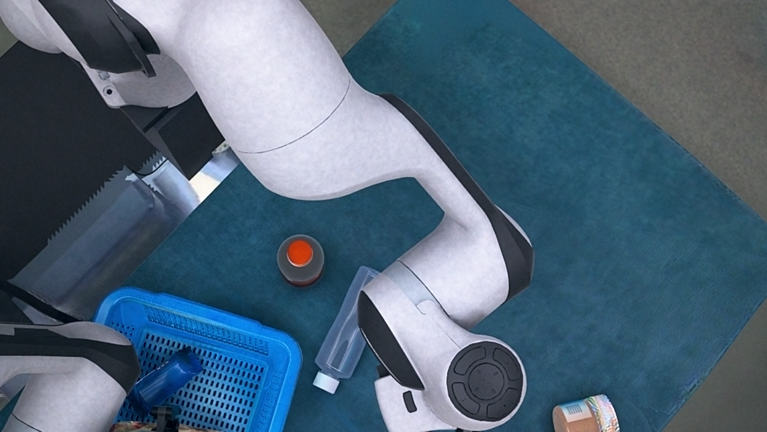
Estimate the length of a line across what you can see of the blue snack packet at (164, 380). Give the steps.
Physical size ≈ 10.7 cm
Opposite edges: (132, 406), (195, 356)
Size in pixels = √((195 − 132)² + (406 − 356)²) = 80 px
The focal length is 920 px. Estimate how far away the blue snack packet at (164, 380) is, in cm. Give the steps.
Distance = focal length × physical size ÷ size in pixels = 920 × 10.7 ÷ 80 = 123.0 cm
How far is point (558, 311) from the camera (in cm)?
132.0
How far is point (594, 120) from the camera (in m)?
1.375
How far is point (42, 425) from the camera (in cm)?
90.0
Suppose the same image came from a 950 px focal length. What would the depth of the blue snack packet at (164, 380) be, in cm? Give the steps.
Distance = focal length × physical size ÷ size in pixels = 950 × 10.7 ÷ 80 = 127.1 cm
